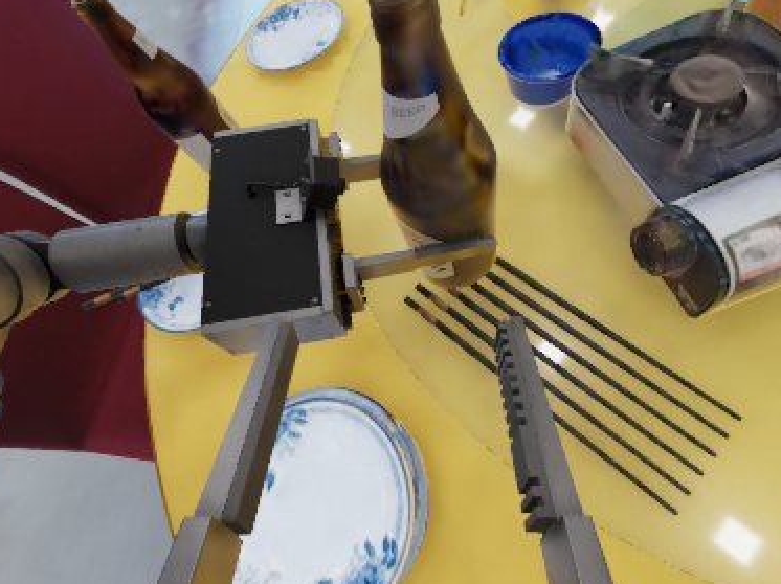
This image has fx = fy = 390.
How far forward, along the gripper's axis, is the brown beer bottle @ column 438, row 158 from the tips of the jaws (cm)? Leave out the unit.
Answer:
11.6
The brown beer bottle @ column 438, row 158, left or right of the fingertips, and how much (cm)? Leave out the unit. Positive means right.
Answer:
+1.9
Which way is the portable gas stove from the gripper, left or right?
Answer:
right
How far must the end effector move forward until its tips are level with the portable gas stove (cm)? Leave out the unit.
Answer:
20.5
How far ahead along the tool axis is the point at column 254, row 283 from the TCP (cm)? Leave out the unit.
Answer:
9.1
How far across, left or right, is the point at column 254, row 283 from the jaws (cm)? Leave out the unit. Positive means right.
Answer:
-9.0
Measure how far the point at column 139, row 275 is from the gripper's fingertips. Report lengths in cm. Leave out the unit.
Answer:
22.6
